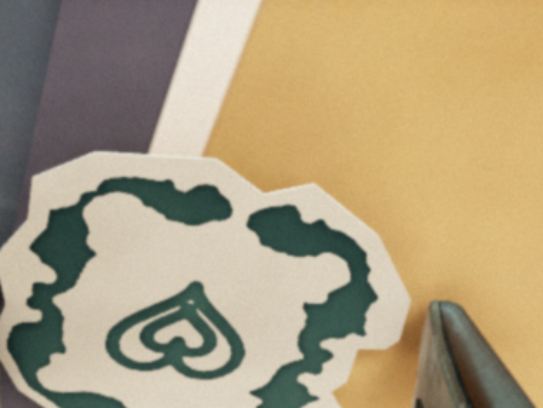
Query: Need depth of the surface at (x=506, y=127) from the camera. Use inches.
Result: 3.8 in
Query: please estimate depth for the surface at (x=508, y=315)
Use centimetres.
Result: 11.8 cm
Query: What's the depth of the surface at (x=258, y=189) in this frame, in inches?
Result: 4.0 in
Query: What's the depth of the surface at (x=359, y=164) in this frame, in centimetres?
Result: 9.9 cm
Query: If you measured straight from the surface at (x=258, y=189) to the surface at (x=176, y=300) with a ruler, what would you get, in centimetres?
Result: 2.0 cm
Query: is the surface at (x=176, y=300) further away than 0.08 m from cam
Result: Yes
